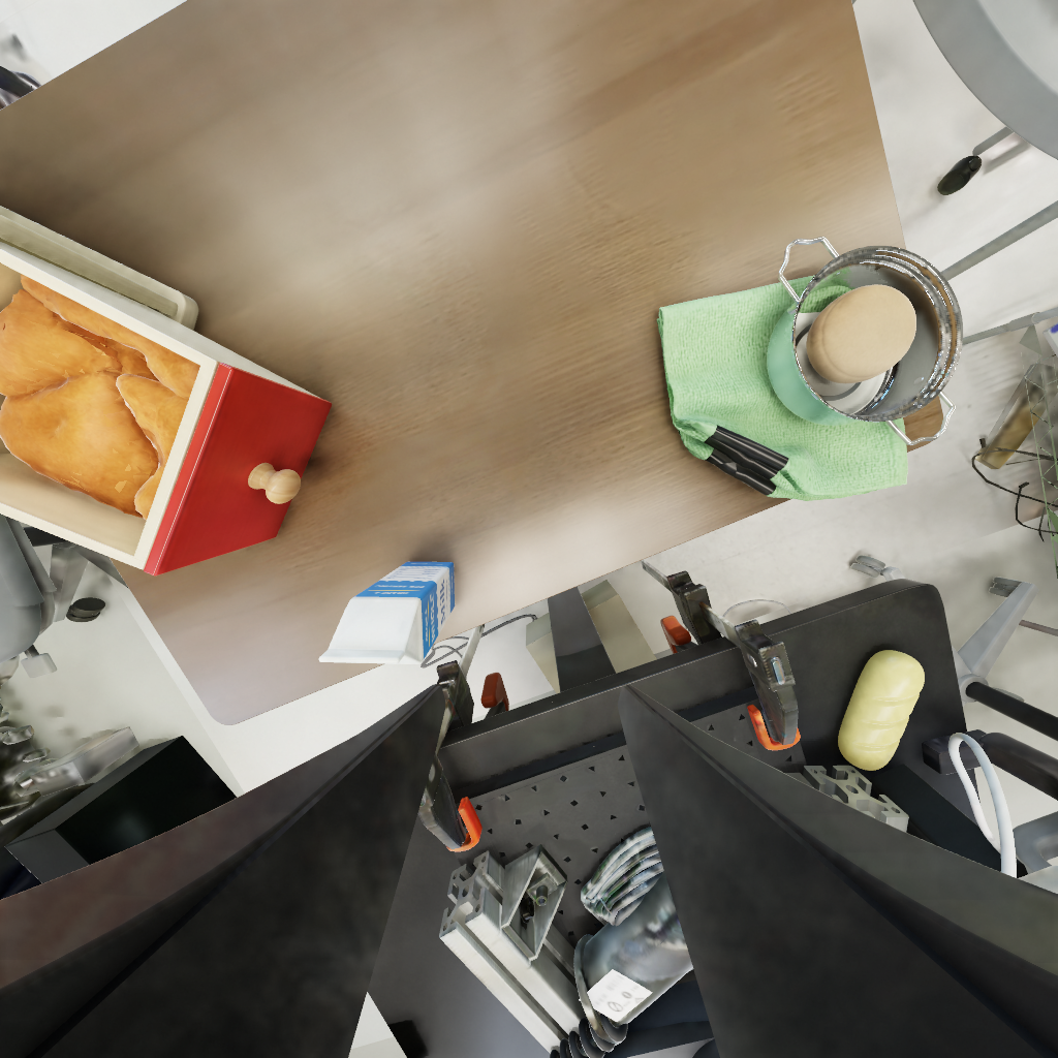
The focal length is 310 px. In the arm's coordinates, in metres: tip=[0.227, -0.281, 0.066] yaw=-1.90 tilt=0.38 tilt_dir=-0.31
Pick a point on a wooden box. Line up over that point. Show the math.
Wooden box: at (234, 477)
Where the gripper would land: (531, 568)
Gap right in the picture ~ -0.168 m
Gap up in the picture ~ 0.071 m
Picture right, in the arm's axes = (cos(yaw), sin(yaw)) = (cos(-1.90), sin(-1.90)) = (-0.323, -0.946)
Picture up, in the arm's axes = (-sin(yaw), cos(yaw)) = (0.946, -0.323)
Move = gap right * picture right + gap up * picture up = -0.168 * (-0.323, -0.946) + 0.071 * (0.946, -0.323) = (0.121, 0.136) m
New position = tip + move = (0.227, -0.281) + (0.121, 0.136) = (0.348, -0.145) m
Length of the move = sqrt(0.121**2 + 0.136**2) = 0.182 m
Lined up to begin with (within 0.02 m)? 0.182 >= 0.02, so no
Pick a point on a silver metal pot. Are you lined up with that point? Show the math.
Silver metal pot: at (933, 364)
Where the gripper would land: (531, 568)
Gap right in the picture ~ 0.242 m
Gap up in the picture ~ 0.137 m
Picture right, in the arm's axes = (cos(yaw), sin(yaw)) = (cos(-1.90), sin(-1.90)) = (-0.323, -0.946)
Picture up, in the arm's axes = (-sin(yaw), cos(yaw)) = (0.946, -0.323)
Move = gap right * picture right + gap up * picture up = 0.242 * (-0.323, -0.946) + 0.137 * (0.946, -0.323) = (0.051, -0.273) m
New position = tip + move = (0.227, -0.281) + (0.051, -0.273) = (0.278, -0.554) m
Length of the move = sqrt(0.051**2 + (-0.273)**2) = 0.278 m
Lined up (within 0.02 m)? 0.278 >= 0.02, so no
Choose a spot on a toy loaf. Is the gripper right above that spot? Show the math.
Toy loaf: at (866, 729)
Where the gripper would land: (531, 568)
Gap right in the picture ~ 0.260 m
Gap up in the picture ~ -0.124 m
Picture right, in the arm's axes = (cos(yaw), sin(yaw)) = (cos(-1.90), sin(-1.90)) = (-0.323, -0.946)
Picture up, in the arm's axes = (-sin(yaw), cos(yaw)) = (0.946, -0.323)
Move = gap right * picture right + gap up * picture up = 0.260 * (-0.323, -0.946) + (-0.124) * (0.946, -0.323) = (-0.201, -0.206) m
New position = tip + move = (0.227, -0.281) + (-0.201, -0.206) = (0.026, -0.487) m
Length of the move = sqrt((-0.201)**2 + (-0.206)**2) = 0.288 m
Lined up (within 0.02 m)? 0.288 >= 0.02, so no
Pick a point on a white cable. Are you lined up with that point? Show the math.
White cable: at (989, 772)
Where the gripper would land: (531, 568)
Gap right in the picture ~ 0.216 m
Gap up in the picture ~ -0.068 m
Picture right, in the arm's axes = (cos(yaw), sin(yaw)) = (cos(-1.90), sin(-1.90)) = (-0.323, -0.946)
Picture up, in the arm's axes = (-sin(yaw), cos(yaw)) = (0.946, -0.323)
Move = gap right * picture right + gap up * picture up = 0.216 * (-0.323, -0.946) + (-0.068) * (0.946, -0.323) = (-0.134, -0.182) m
New position = tip + move = (0.227, -0.281) + (-0.134, -0.182) = (0.093, -0.463) m
Length of the move = sqrt((-0.134)**2 + (-0.182)**2) = 0.226 m
Lined up (within 0.02 m)? 0.226 >= 0.02, so no
